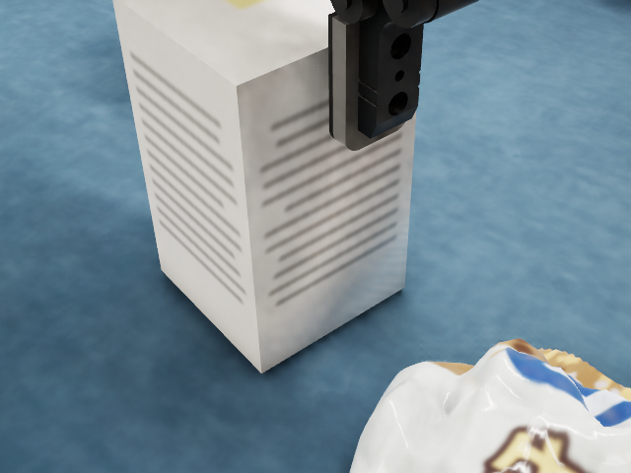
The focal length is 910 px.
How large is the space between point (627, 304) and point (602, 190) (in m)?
0.063

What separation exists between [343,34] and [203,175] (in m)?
0.069

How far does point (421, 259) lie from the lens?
0.335 m

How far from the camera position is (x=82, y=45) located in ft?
1.492

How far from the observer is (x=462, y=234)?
0.345 meters

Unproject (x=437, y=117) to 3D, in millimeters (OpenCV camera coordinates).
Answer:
(54, -52, 402)

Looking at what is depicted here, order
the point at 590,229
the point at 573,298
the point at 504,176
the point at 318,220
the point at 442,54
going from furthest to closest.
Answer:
1. the point at 442,54
2. the point at 504,176
3. the point at 590,229
4. the point at 573,298
5. the point at 318,220

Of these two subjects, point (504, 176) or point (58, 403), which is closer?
point (58, 403)

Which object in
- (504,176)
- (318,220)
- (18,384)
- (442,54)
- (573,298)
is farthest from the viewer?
(442,54)

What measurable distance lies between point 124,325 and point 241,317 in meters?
0.050

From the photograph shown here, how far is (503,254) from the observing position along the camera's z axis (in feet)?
1.102

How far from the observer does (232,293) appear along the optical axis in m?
0.284

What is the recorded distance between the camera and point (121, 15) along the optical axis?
259 millimetres

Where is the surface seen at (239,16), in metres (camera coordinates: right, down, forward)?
(-0.021, -0.060, 0.248)

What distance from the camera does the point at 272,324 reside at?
28.3 centimetres

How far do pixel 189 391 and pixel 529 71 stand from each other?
235 mm

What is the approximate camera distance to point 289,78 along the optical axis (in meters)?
0.232

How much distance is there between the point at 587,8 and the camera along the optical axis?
18.66 inches

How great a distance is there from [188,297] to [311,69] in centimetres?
11.4

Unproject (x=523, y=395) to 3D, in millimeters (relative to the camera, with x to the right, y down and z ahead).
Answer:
(50, 38, 221)

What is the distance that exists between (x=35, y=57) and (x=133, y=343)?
201 mm

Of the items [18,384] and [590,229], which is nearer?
[18,384]

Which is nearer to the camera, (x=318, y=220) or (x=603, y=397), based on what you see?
(x=603, y=397)
